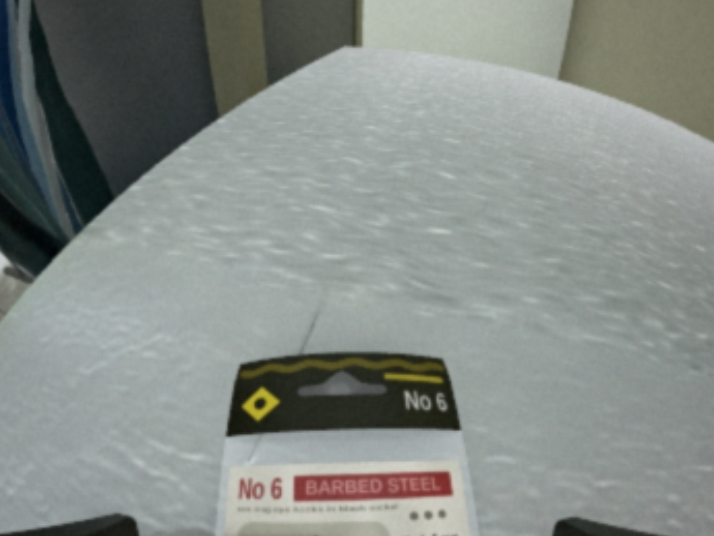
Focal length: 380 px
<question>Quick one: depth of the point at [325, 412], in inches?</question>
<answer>4 in</answer>
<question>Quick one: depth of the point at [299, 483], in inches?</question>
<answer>3 in</answer>
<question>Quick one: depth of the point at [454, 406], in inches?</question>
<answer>4 in</answer>
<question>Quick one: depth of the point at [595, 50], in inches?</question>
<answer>48 in</answer>
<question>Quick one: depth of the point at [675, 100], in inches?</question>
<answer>26 in</answer>
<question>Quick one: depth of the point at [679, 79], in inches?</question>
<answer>25 in</answer>
